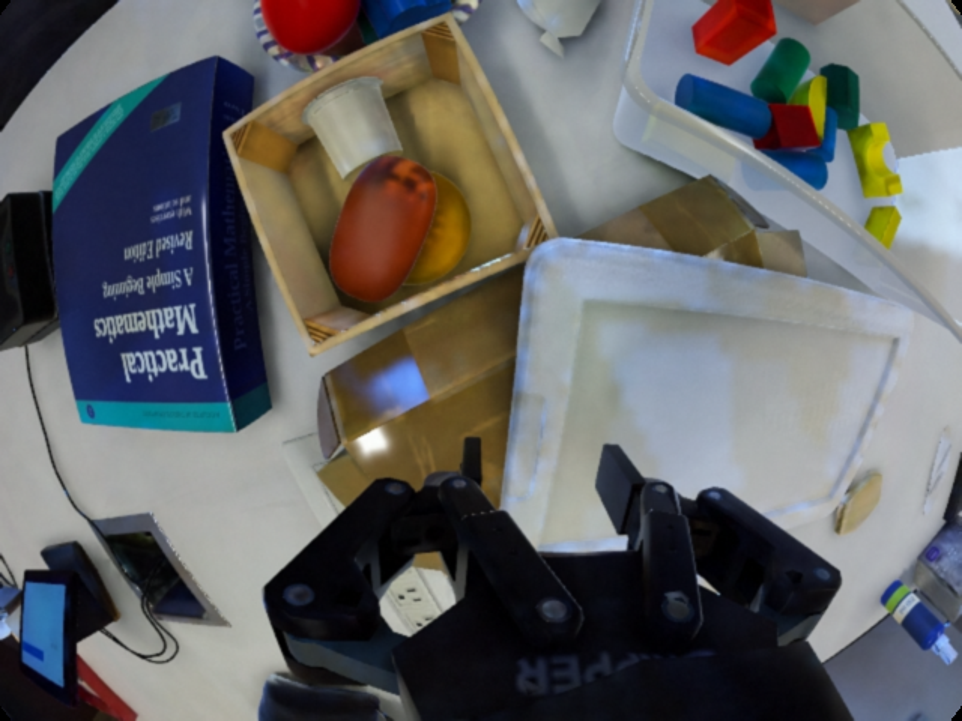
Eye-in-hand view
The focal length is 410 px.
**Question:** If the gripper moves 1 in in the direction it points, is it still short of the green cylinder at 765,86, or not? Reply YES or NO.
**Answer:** YES

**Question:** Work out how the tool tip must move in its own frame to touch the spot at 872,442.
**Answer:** right by 14.8 in, down by 2.6 in, forward by 3.6 in

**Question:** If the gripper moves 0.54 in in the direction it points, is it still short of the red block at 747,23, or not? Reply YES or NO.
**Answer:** YES

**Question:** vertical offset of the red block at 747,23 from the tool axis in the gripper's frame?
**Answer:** up by 9.3 in

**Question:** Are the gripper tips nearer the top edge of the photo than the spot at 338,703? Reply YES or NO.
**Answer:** YES

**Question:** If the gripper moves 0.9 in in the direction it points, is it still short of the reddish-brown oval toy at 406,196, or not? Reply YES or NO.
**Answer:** YES

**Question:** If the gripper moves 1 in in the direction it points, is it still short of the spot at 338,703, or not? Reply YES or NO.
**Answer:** YES

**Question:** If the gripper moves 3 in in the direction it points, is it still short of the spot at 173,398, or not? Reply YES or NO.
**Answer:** NO

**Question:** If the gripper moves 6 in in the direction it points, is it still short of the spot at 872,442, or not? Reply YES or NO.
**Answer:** NO

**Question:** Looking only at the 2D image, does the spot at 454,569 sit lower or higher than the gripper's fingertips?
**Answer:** lower

